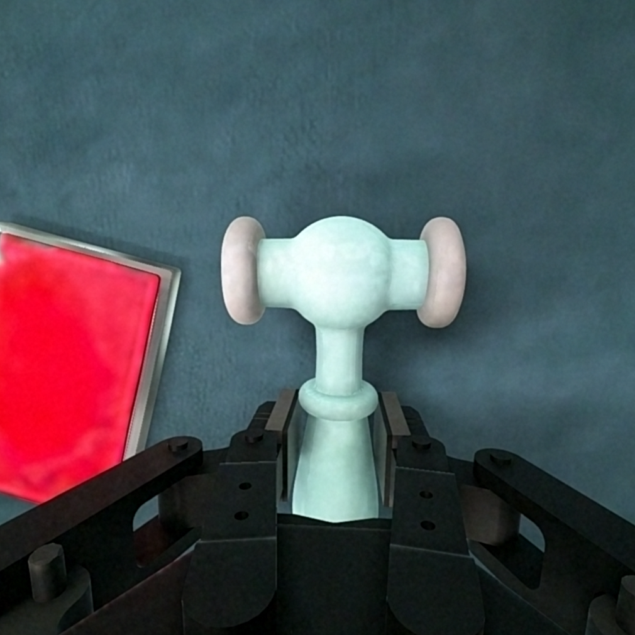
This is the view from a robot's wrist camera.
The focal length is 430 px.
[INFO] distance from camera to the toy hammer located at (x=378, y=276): 123 mm
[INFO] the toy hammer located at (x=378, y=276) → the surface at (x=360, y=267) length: 6 mm
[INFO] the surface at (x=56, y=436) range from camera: 191 mm
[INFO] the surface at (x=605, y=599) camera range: 74 mm
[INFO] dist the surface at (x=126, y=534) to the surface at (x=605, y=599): 90 mm
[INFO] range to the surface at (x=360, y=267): 121 mm
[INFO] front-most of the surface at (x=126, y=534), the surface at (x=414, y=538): the surface at (x=414, y=538)
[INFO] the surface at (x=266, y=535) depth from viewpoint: 70 mm
